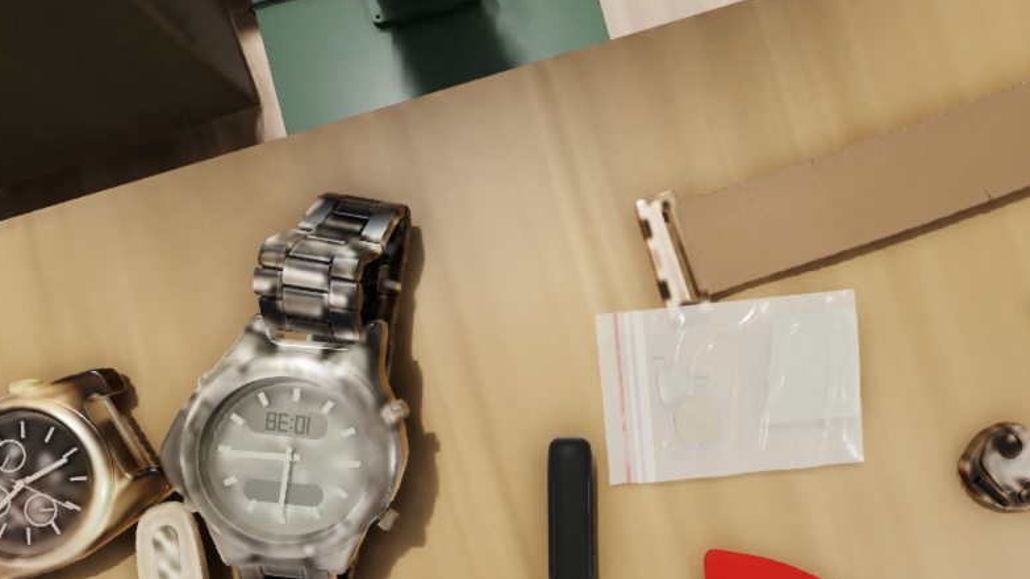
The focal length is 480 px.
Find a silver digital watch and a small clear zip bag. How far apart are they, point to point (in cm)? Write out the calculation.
Silver digital watch: pixel (332, 444), depth ≈ 9.3 cm
Small clear zip bag: pixel (684, 390), depth ≈ 10.7 cm
Offset across the image ≈ 7.4 cm
Depth offset = 10.7 - 9.3 = 1.4 cm
Straight-line distance = √(offset across the image² + depth offset²) = √(7.4² + 1.4²) = 7.5 cm
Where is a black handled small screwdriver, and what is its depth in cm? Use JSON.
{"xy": [572, 573], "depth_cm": 10.3}
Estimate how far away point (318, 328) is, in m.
0.094
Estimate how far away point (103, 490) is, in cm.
10.4
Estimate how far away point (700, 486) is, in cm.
11.3
